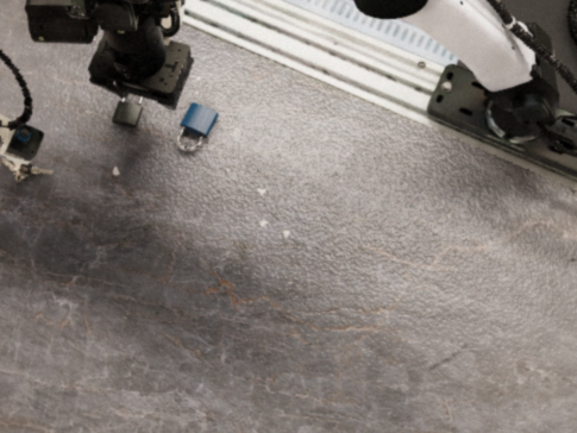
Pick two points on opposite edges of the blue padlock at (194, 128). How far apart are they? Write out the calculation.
Real size ≈ 6.2 cm
Endpoints: (183, 149), (206, 107)
Size in the image = √((206 − 183)² + (149 − 107)²) = 48 px
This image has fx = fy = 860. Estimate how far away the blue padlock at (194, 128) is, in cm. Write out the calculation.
Depth = focal length × real size / size in the image = 860 × 6.2 / 48 = 111.1 cm
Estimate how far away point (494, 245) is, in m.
0.989
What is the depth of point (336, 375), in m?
0.933
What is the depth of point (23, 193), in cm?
104.5
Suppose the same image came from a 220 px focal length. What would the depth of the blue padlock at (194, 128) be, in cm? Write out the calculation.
Depth = focal length × real size / size in the image = 220 × 6.2 / 48 = 28.4 cm
